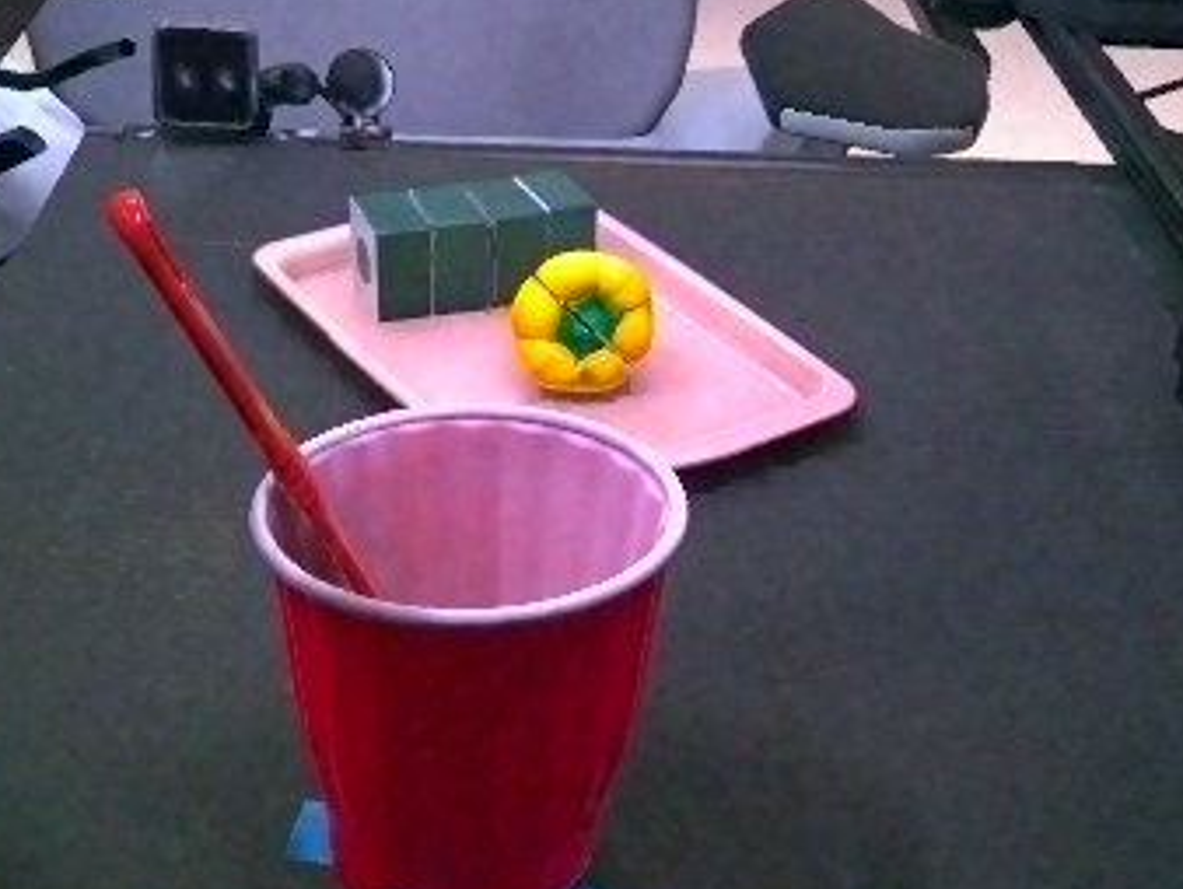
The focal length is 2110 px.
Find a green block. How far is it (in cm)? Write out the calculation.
Location: (456, 285)
Edges: (444, 186), (468, 310)
Apparent span = sqrt((468 - 444)^2 + (310 - 186)^2) = 126 px
Physical span: about 5.0 cm
Distance from the camera = focal length * physical span / apparent span = 2110 * 5.0 / 126 = 83.7 cm
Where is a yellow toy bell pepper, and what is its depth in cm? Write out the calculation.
Location: (575, 274)
Edges: (567, 252), (650, 335)
Apparent span = sqrt((650 - 567)^2 + (335 - 252)^2) = 117 px
Physical span: about 4.2 cm
Distance from the camera = focal length * physical span / apparent span = 2110 * 4.2 / 117 = 75.7 cm
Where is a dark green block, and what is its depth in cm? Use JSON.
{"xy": [554, 190], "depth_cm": 82.4}
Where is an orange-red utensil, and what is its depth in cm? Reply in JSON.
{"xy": [131, 222], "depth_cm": 44.2}
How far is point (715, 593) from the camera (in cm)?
66.4
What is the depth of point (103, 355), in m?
0.773
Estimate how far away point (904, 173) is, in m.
0.972
